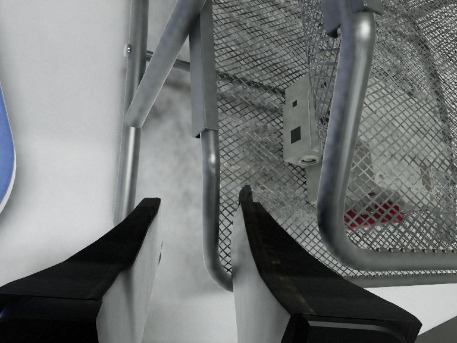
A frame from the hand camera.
How far is the spot at pixel (274, 165) beyond where the jaws currently end, along the gripper axis (inches)? Format: JSON
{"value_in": 4.0}
How far is the spot at pixel (424, 201) beyond where the jaws currently end, along the gripper axis (inches)? Format: JSON
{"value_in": 1.0}
How far is the spot at pixel (167, 1) beyond where the jaws currently end, along the gripper axis (inches)? Format: JSON
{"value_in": 5.6}
how far should the hand go to the side and up or down to be in front of the spot at pixel (167, 1)
(in inches) Format: JSON Positive means right and up.
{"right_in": -1.2, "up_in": 2.9}
